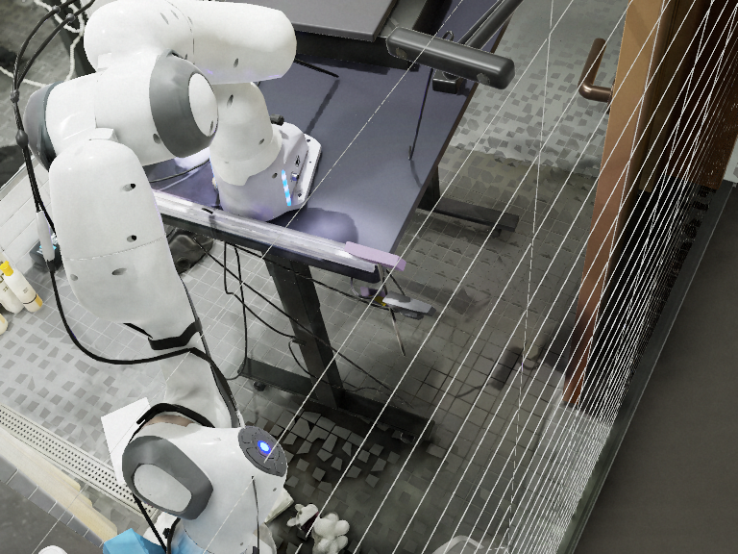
Let me know whether the plush dog @ (327,523) is farther from the camera than 3 m.
a: Yes b: No
Answer: b
Let me know whether the cream bottle @ (32,301) is farther from the camera than 1 m.
a: Yes b: No
Answer: a
Let me know whether the spot at (121,386) is farther from the camera than 1 m.
a: Yes b: No
Answer: a
